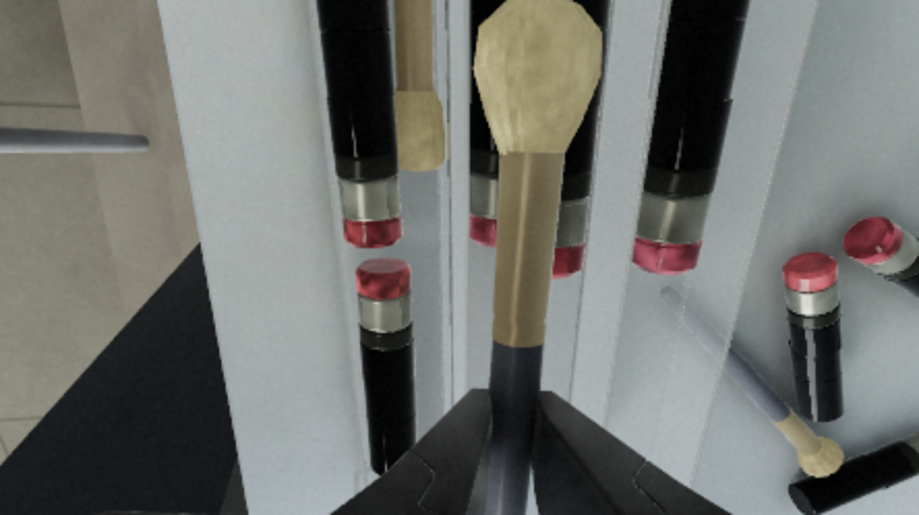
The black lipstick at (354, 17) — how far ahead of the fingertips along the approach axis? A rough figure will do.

0.05 m.

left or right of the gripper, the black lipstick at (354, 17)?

Left.

